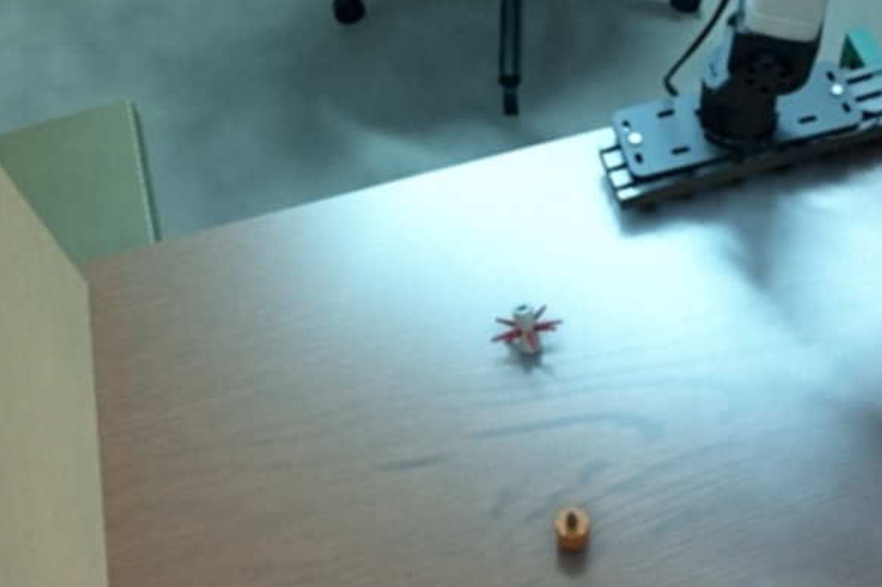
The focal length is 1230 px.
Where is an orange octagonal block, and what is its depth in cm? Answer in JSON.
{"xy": [571, 537], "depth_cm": 86.7}
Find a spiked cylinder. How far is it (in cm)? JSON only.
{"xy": [528, 327], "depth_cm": 95.8}
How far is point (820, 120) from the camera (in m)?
1.021
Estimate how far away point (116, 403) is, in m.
0.980
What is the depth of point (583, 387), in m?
0.957
